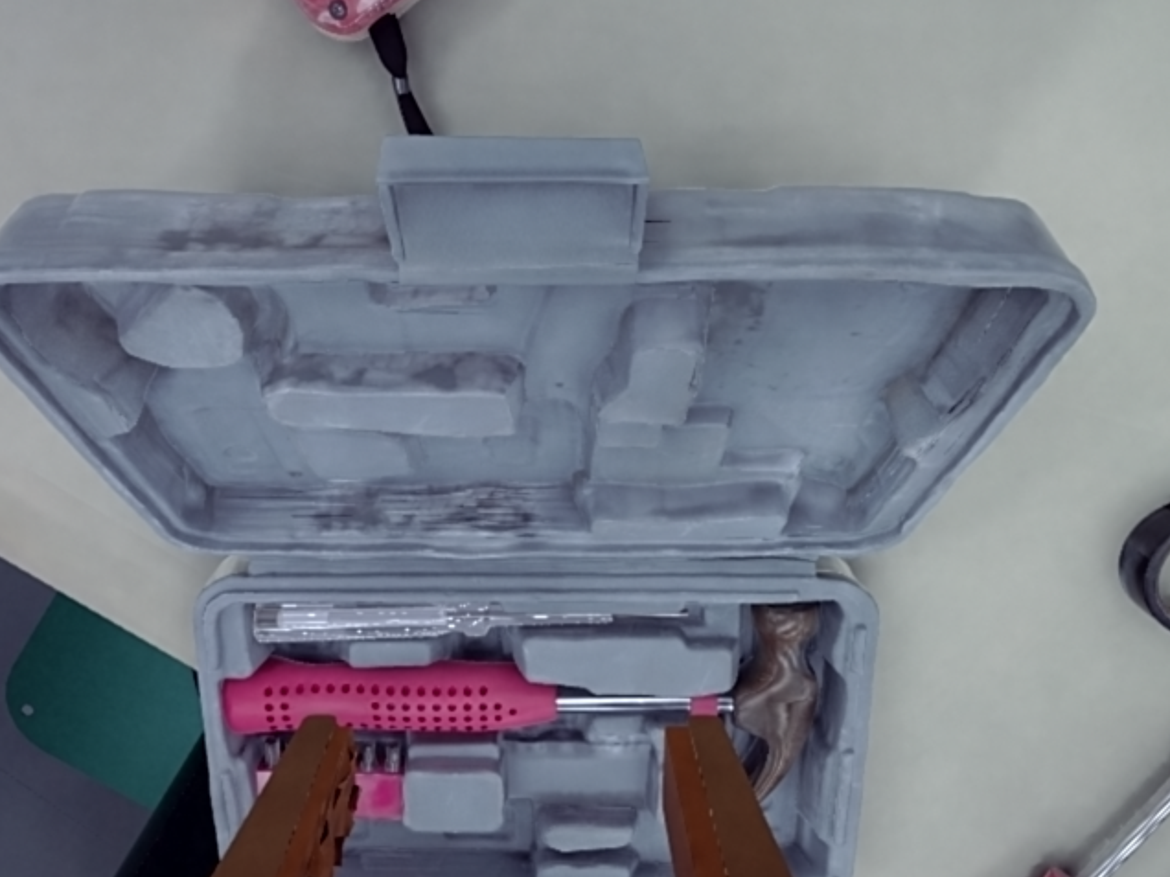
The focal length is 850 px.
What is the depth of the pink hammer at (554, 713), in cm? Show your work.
Actual span ≈ 17.5 cm
Opposite edges: (235, 732), (816, 699)
Span in the image = √((816 - 235)² + (732 - 699)²) = 582 px
Depth = focal length · actual span / span in the image = 850 · 17.5 / 582 = 25.6 cm
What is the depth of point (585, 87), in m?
0.231
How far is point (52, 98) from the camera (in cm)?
23.3
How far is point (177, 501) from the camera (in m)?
0.223
